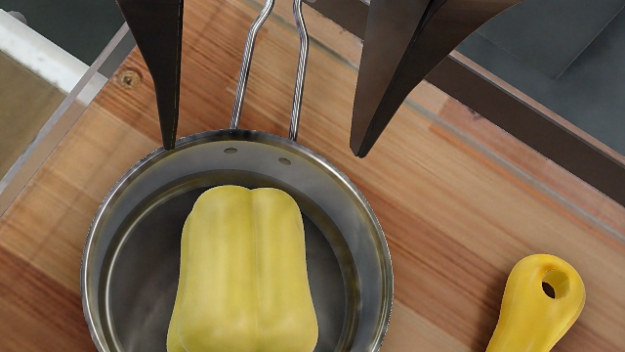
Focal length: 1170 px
Say which is more distant from the camera: the spot at pixel (x=171, y=128) or the spot at pixel (x=225, y=133).
the spot at pixel (x=225, y=133)
Say the depth of the knife located at (x=523, y=308).
about 39.9 cm
From where this photo was taken, how far away is the spot at pixel (x=357, y=93)?
about 35.5 cm
Quick one: depth of the spot at pixel (x=313, y=156)?
about 38.9 cm
